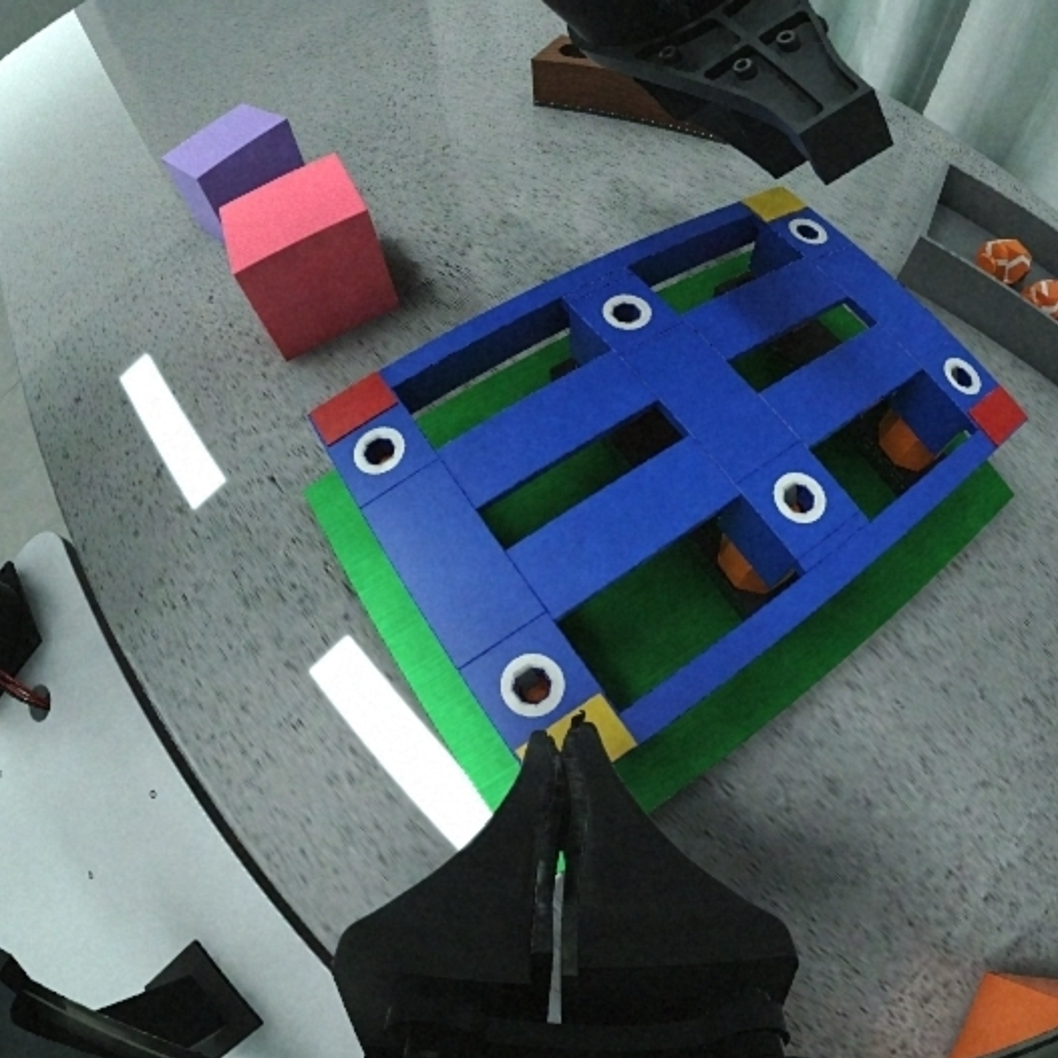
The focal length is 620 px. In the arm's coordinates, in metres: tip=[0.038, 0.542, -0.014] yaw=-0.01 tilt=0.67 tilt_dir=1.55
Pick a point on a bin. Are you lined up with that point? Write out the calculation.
Bin: at (938, 234)
Where the gripper would land if it went straight down: (570, 756)
Gap right in the picture ~ 0.211 m
Gap up in the picture ~ 0.273 m
Picture right, in the arm's axes = (cos(yaw), sin(yaw)) = (cos(-0.01), sin(-0.01)) = (1.000, -0.010)
Picture up, in the arm's axes = (-sin(yaw), cos(yaw)) = (0.010, 1.000)
Move = gap right * picture right + gap up * picture up = 0.211 * (1.000, -0.010) + 0.273 * (0.010, 1.000) = (0.214, 0.271) m
Target = tip + move = (0.038, 0.542) + (0.214, 0.271) = (0.252, 0.813) m
Length of the move = sqrt(0.214**2 + 0.271**2) = 0.345 m
Lined up (within 0.02 m)? 0.345 >= 0.02, so no
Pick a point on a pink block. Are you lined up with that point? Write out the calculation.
Pink block: at (278, 264)
Where the gripper would land if it went straight down: (570, 756)
Gap right in the picture ~ -0.117 m
Gap up in the picture ~ 0.177 m
Picture right, in the arm's axes = (cos(yaw), sin(yaw)) = (cos(-0.01), sin(-0.01)) = (1.000, -0.010)
Picture up, in the arm's axes = (-sin(yaw), cos(yaw)) = (0.010, 1.000)
Move = gap right * picture right + gap up * picture up = -0.117 * (1.000, -0.010) + 0.177 * (0.010, 1.000) = (-0.115, 0.178) m
Target = tip + move = (0.038, 0.542) + (-0.115, 0.178) = (-0.077, 0.720) m
Length of the move = sqrt((-0.115)**2 + 0.178**2) = 0.212 m
Lined up (within 0.02 m)? 0.212 >= 0.02, so no
